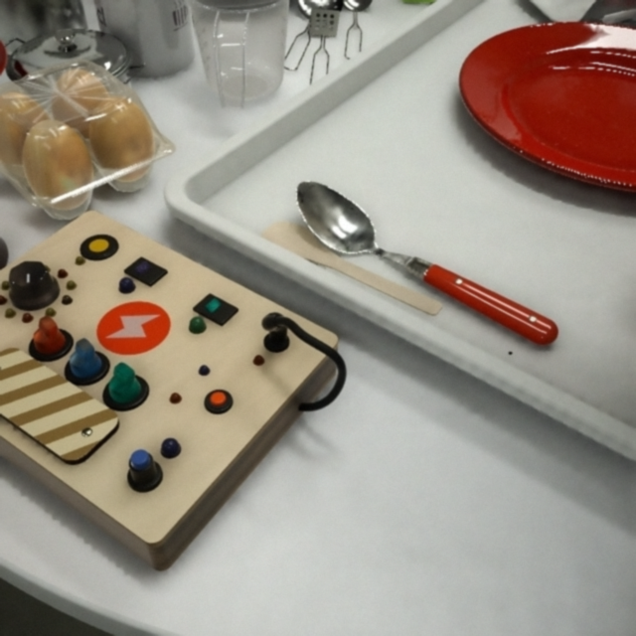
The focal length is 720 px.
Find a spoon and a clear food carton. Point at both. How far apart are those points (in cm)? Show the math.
Spoon: pixel (343, 214), depth ≈ 49.3 cm
Clear food carton: pixel (54, 158), depth ≈ 45.9 cm
Gap across the image ≈ 18.7 cm
Depth gap = 49.3 − 45.9 = 3.4 cm
Distance = √(gap across the image² + depth gap²) = √(18.7² + 3.4²) = 19.0 cm
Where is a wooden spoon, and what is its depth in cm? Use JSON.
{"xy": [312, 249], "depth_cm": 47.7}
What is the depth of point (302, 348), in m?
0.39
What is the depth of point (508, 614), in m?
0.32
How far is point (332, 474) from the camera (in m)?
0.37
